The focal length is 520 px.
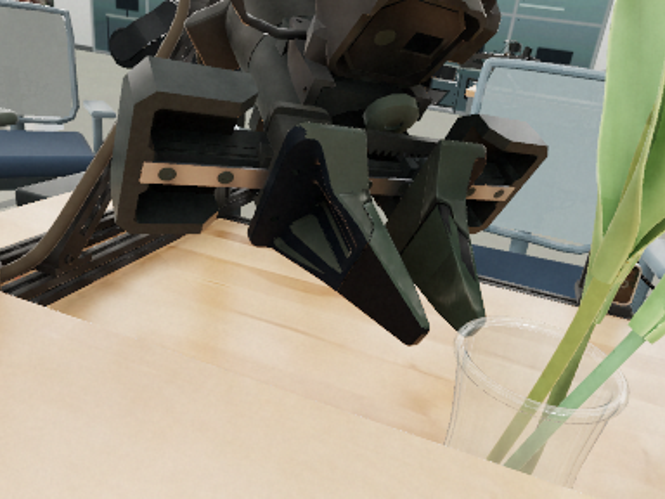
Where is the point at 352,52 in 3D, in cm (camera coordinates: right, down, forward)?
(0.7, -7.3, 19.2)

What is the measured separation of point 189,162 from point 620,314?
17.96 inches

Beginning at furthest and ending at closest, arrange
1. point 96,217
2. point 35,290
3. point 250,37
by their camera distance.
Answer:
point 96,217 > point 35,290 > point 250,37

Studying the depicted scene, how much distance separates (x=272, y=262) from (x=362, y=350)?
0.161 metres

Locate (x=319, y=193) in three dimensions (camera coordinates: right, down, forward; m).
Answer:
(-0.005, -0.021, 0.196)

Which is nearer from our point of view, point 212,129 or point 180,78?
point 180,78

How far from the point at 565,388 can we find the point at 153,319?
31.6 cm

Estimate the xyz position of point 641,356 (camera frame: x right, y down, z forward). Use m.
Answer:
(0.258, 0.089, 0.425)

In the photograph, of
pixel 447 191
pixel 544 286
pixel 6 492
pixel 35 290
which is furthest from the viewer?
pixel 544 286

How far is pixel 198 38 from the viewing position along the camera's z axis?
0.915ft

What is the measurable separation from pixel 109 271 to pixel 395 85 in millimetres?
328

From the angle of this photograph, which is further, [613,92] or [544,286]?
[544,286]

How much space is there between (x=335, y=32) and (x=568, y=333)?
13.4cm

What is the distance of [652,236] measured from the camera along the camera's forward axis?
0.093m

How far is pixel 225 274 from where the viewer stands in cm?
47.4

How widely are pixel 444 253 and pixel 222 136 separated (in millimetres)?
93

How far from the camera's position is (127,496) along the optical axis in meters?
0.079

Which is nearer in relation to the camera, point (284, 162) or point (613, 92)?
point (613, 92)

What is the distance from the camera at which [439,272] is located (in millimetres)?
198

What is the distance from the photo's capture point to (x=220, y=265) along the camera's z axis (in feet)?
1.606

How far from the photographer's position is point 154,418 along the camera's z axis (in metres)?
0.095

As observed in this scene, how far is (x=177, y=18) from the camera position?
18.33 inches

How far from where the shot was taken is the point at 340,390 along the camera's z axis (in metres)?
0.340
